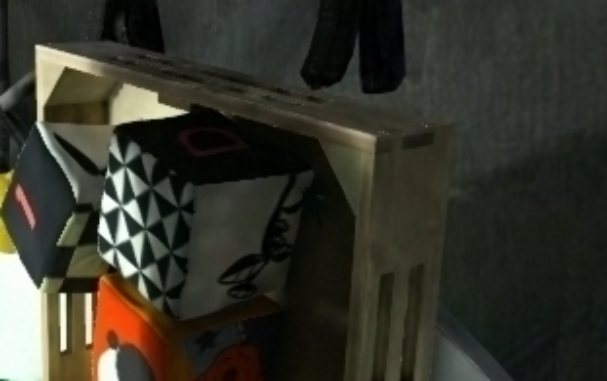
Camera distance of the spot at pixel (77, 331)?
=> 74.7 cm
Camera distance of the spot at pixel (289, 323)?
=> 61.1 cm
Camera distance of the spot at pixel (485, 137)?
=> 143.8 cm
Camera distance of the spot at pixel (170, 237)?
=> 54.7 cm
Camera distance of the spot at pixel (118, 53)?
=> 66.5 cm
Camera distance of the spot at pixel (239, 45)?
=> 179.3 cm
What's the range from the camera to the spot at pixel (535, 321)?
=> 141.7 cm
